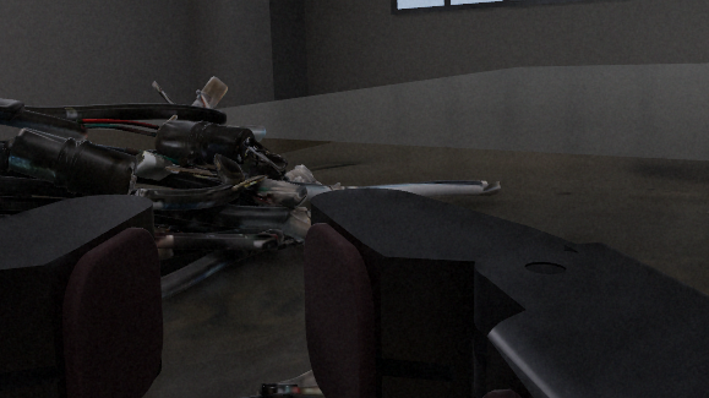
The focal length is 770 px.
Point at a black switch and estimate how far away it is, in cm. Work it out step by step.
Pixel: (105, 164)
Opposite edges: (4, 143), (135, 184)
Size in the image = √((135 − 4)² + (184 − 143)²) = 137 px
Real size ≈ 5.9 cm
Depth = focal length × real size ÷ size in the image = 770 × 5.9 ÷ 137 = 33.2 cm
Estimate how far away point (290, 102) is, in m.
1.428
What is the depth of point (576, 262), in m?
0.099
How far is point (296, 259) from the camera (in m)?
0.393
